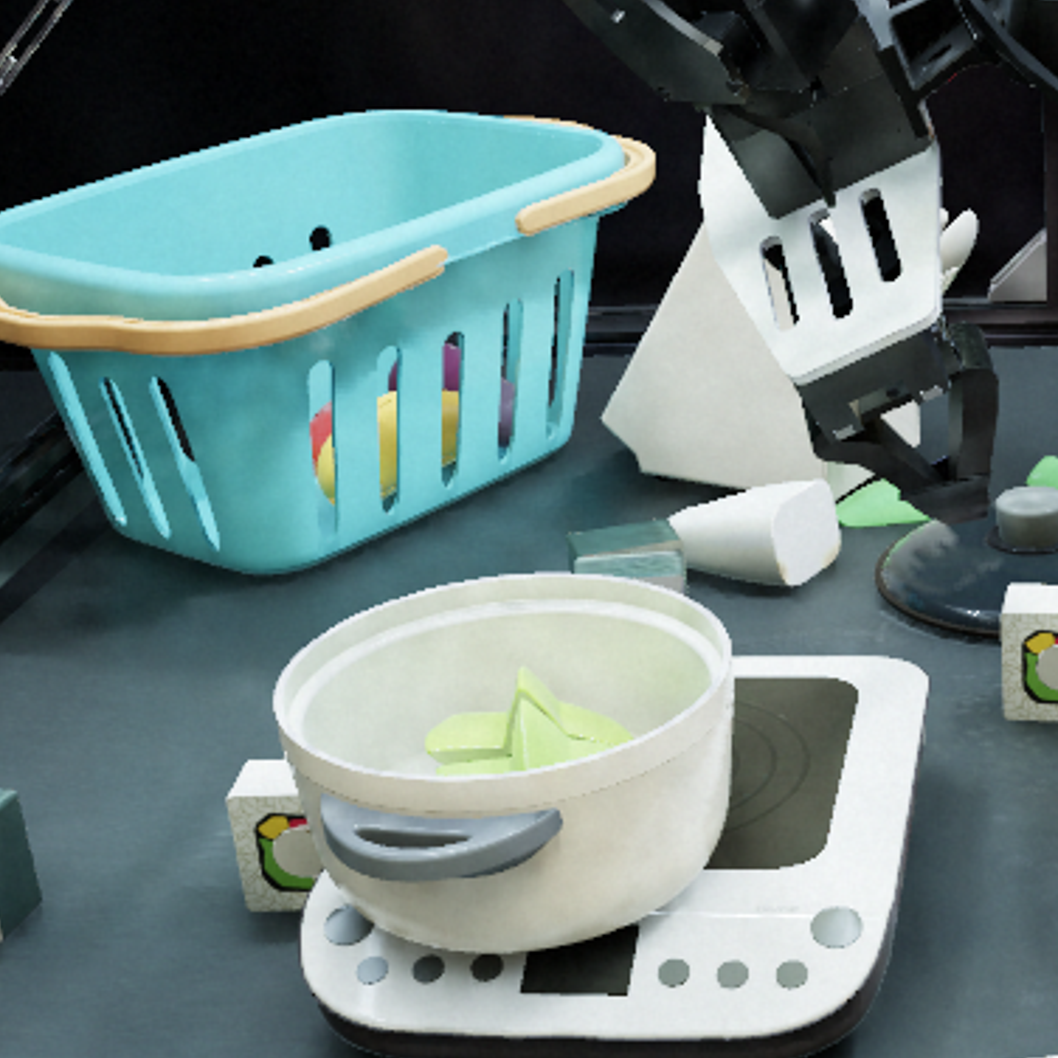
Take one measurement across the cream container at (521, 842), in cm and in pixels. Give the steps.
Real span: about 10.7 cm
Edge pixels: (295, 787), (731, 739)
Apparent span = sqrt((731 - 295)^2 + (787 - 739)^2) = 439 px
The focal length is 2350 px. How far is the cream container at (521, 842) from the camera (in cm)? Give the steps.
Distance from the camera = focal length * real span / apparent span = 2350 * 10.7 / 439 = 57.3 cm
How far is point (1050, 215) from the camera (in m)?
1.055
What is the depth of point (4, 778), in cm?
76.6
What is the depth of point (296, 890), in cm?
67.3
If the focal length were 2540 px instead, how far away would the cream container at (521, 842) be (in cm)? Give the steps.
Distance from the camera = focal length * real span / apparent span = 2540 * 10.7 / 439 = 61.9 cm
